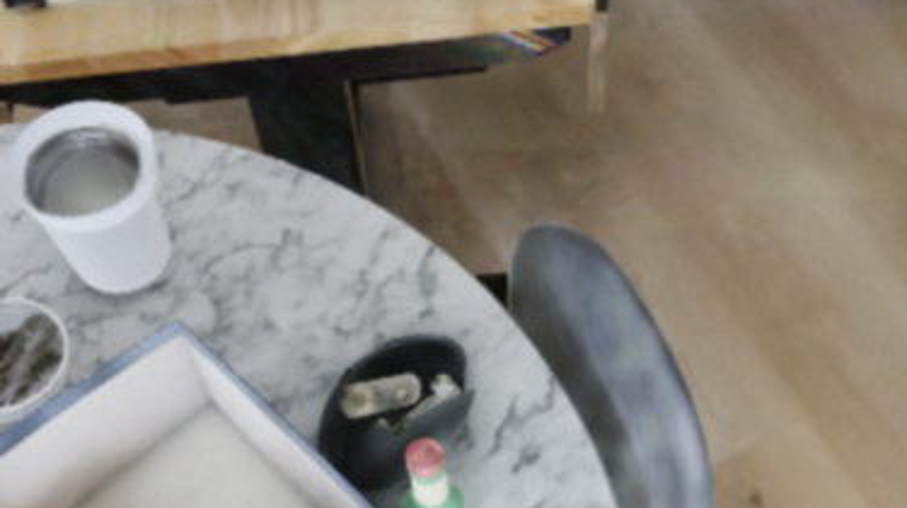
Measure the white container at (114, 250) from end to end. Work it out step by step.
True size ≈ 16.0 cm
Edges: (43, 116), (166, 264)
Apparent size = √((166 - 43)² + (264 - 116)²) = 192 px
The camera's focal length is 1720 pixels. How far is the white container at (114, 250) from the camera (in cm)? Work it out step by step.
Distance from the camera = focal length × true size / apparent size = 1720 × 16.0 / 192 = 143.3 cm
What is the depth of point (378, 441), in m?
1.304
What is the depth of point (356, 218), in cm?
149.9
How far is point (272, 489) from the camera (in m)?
1.358
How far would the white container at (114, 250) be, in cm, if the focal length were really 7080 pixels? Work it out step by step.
Distance from the camera = focal length × true size / apparent size = 7080 × 16.0 / 192 = 590.0 cm
